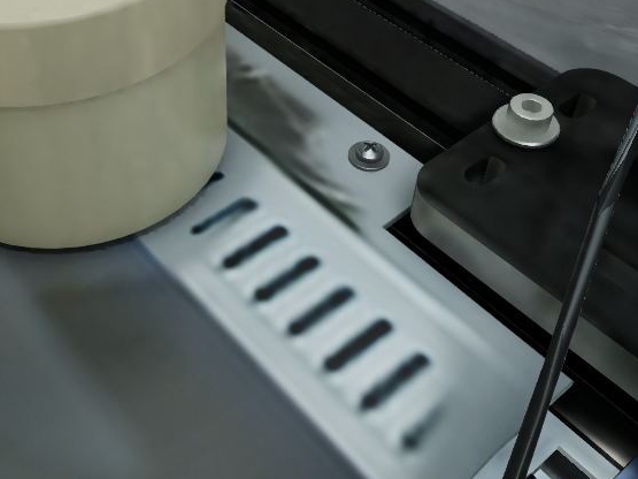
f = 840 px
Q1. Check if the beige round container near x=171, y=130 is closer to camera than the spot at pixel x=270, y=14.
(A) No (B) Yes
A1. (B)

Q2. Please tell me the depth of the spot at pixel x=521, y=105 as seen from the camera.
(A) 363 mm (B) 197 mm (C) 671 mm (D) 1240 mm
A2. (B)

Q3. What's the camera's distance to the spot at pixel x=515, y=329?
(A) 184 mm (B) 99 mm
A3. (A)

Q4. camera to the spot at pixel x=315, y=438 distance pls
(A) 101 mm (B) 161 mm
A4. (B)

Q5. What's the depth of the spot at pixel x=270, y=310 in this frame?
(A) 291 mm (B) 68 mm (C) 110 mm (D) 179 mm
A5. (D)

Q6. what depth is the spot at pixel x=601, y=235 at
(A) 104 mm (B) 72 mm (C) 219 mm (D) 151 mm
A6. (D)

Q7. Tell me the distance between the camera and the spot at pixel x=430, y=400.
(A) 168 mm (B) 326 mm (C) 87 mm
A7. (A)

